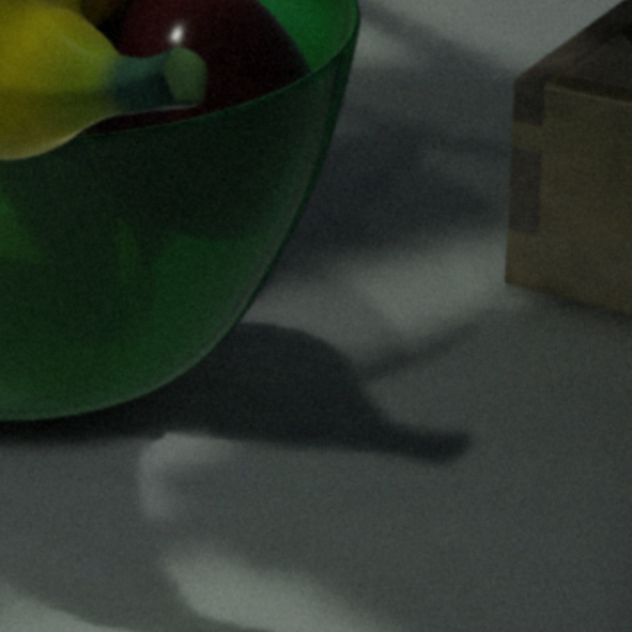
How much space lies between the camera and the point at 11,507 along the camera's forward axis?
67.3cm

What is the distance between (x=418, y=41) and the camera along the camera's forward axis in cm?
91.5

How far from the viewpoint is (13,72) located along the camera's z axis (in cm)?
59.6

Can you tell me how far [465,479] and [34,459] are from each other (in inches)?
3.59

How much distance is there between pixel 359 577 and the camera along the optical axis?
651 millimetres

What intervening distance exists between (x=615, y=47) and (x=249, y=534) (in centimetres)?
17.1

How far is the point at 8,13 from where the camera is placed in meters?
0.604

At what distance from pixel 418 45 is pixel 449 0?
1.46 inches

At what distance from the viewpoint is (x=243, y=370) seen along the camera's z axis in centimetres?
73.1

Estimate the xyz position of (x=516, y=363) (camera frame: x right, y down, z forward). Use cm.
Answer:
(4.5, 1.1, 73.6)

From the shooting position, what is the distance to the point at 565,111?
0.746m

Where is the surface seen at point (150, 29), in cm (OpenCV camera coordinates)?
(-3.5, -6.0, 68.0)

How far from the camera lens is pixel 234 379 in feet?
2.386

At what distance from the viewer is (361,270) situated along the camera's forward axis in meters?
0.779

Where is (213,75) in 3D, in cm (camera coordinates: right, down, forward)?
(-2.1, -5.0, 67.5)
